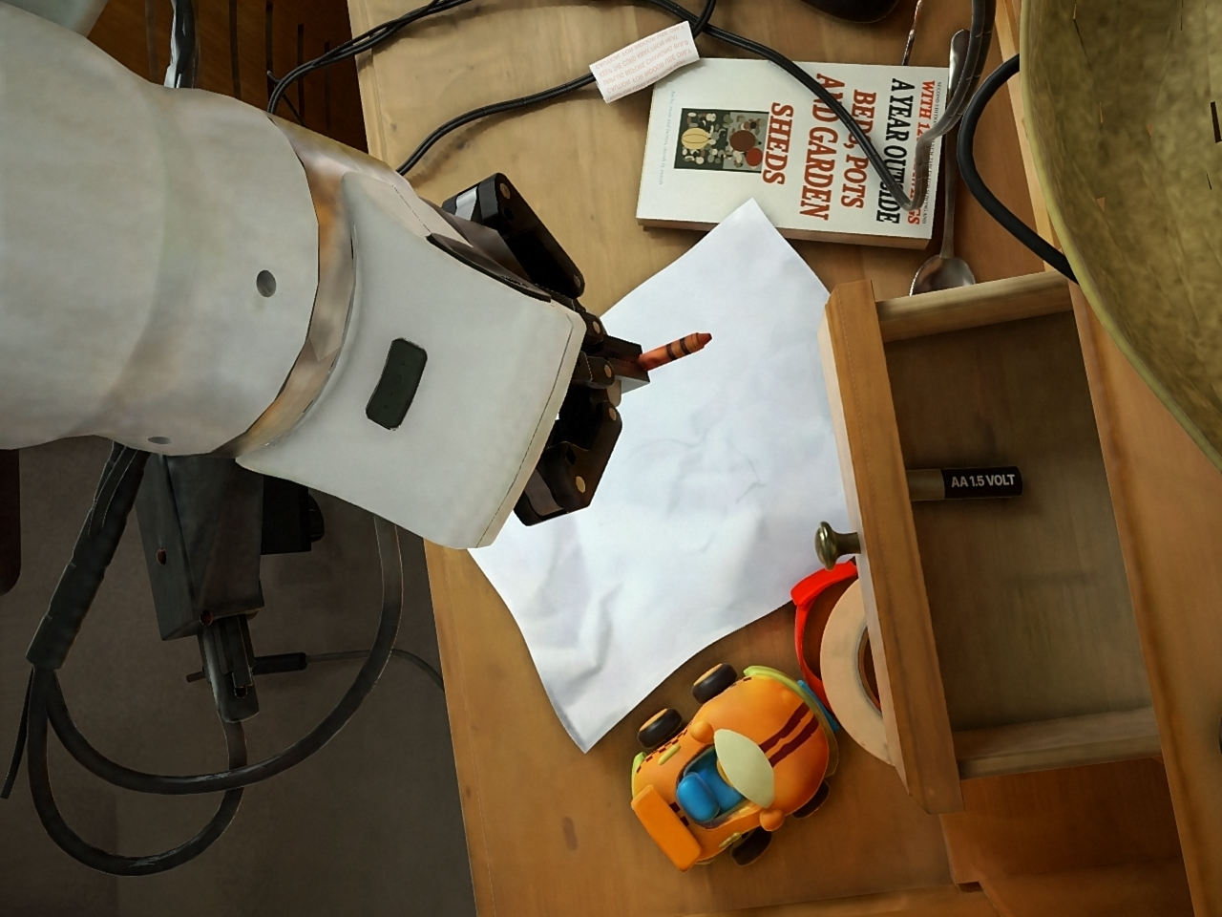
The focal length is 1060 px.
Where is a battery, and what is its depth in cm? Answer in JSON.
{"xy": [980, 479], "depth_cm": 46.6}
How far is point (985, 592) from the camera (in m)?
0.476
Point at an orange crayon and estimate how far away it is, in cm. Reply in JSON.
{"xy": [656, 356], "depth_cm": 44.6}
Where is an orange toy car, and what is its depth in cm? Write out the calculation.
Pixel: (773, 737)
Opposite edges: (649, 833), (816, 696)
Size in pixels = sqrt((816 - 649)^2 + (833 - 696)^2) = 216 px
True size: about 12.4 cm
Depth = focal length * true size / size in pixels = 1060 * 12.4 / 216 = 60.9 cm
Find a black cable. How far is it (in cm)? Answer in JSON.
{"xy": [630, 74], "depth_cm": 66.1}
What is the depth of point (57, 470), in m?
1.507
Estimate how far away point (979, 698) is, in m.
0.473
